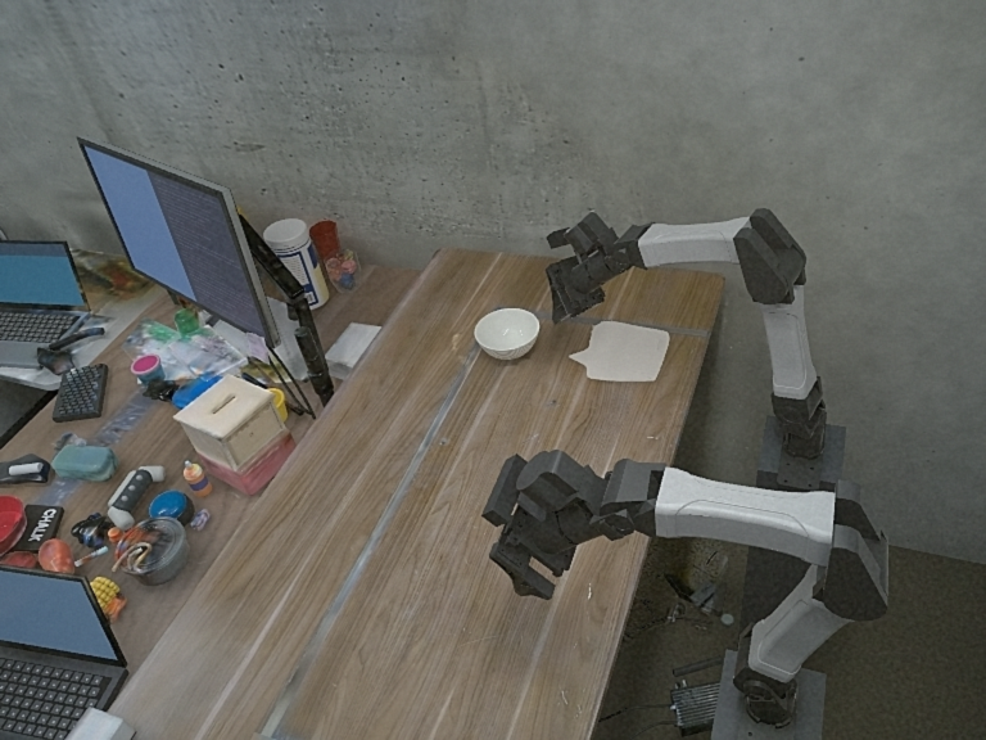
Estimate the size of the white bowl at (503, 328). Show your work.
Physical span ~ 13.6 cm
Endpoints: (475, 334), (537, 334)
Apparent span = 537 - 475 = 62 px
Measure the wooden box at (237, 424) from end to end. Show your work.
Physical span ~ 16.6 cm
Endpoints: (209, 388), (258, 450)
Apparent span = sqrt((258 - 209)**2 + (450 - 388)**2) = 79 px
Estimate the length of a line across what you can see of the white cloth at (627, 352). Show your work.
Physical span ~ 16.6 cm
Endpoints: (586, 348), (664, 356)
Apparent span = sqrt((664 - 586)**2 + (356 - 348)**2) = 78 px
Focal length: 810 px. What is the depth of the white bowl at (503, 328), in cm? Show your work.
Distance = focal length * physical span / apparent span = 810 * 13.6 / 62 = 177.7 cm
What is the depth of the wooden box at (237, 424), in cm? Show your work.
Distance = focal length * physical span / apparent span = 810 * 16.6 / 79 = 170.2 cm
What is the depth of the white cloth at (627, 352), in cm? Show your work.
Distance = focal length * physical span / apparent span = 810 * 16.6 / 78 = 172.4 cm
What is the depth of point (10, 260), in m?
2.40
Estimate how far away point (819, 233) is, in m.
1.73
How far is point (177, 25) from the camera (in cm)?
199.0
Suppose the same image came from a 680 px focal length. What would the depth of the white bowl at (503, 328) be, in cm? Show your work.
Distance = focal length * physical span / apparent span = 680 * 13.6 / 62 = 149.2 cm
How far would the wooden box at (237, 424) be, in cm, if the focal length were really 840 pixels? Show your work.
Distance = focal length * physical span / apparent span = 840 * 16.6 / 79 = 176.5 cm
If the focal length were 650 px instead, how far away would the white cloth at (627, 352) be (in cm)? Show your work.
Distance = focal length * physical span / apparent span = 650 * 16.6 / 78 = 138.3 cm
